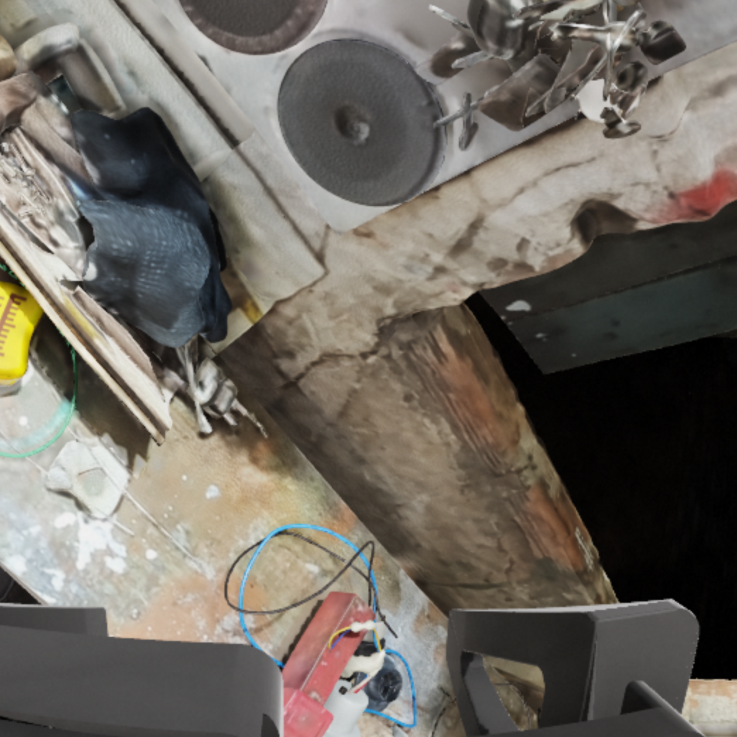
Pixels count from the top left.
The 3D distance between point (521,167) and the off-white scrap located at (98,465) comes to 0.377 m.
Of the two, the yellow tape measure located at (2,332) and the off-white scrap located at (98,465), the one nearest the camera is the yellow tape measure.
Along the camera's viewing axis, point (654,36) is 0.231 m out.
